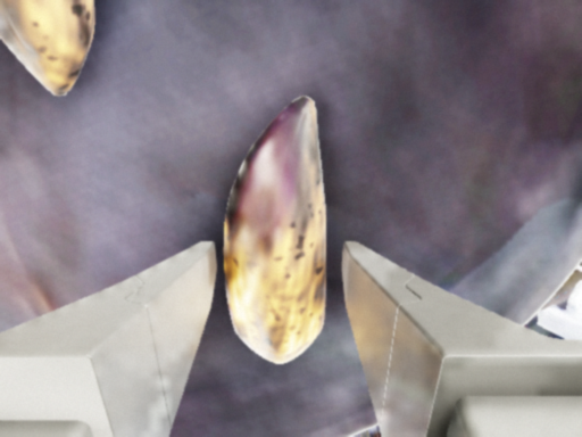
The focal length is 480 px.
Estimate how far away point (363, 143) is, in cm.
14.2
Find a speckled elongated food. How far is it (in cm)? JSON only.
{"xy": [271, 206], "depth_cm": 12.4}
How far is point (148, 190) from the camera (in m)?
0.15
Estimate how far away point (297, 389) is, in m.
0.19
